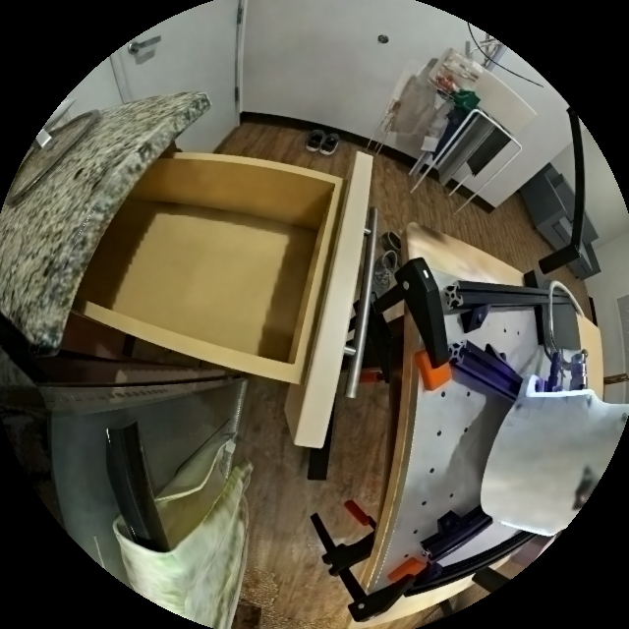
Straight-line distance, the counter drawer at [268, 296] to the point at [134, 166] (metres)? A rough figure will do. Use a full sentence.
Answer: A string stretched from the counter drawer at [268, 296] to the point at [134, 166] would measure 0.17m.
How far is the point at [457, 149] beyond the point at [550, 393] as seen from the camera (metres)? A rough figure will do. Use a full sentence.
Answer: The depth gap between the point at [550, 393] and the farther point at [457, 149] is 0.90m.
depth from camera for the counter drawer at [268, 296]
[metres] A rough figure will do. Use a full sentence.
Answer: The distance from the camera to the counter drawer at [268, 296] comes out to 0.22m.
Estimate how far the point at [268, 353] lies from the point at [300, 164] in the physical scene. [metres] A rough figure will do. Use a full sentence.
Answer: The Euclidean distance from the point at [300, 164] to the point at [268, 353] measures 1.44m.
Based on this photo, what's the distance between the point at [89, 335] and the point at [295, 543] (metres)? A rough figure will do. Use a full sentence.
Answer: From the point at [89, 335] to the point at [295, 543] it is 1.20m.
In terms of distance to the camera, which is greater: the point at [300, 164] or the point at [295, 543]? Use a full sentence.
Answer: Comparing the point at [300, 164] with the point at [295, 543], the object at greater depth is the point at [300, 164].
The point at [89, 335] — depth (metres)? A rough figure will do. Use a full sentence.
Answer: From where the picture was taken, the point at [89, 335] is about 0.15m away.
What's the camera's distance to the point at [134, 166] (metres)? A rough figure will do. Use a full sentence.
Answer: The point at [134, 166] sits 0.11m from the camera.
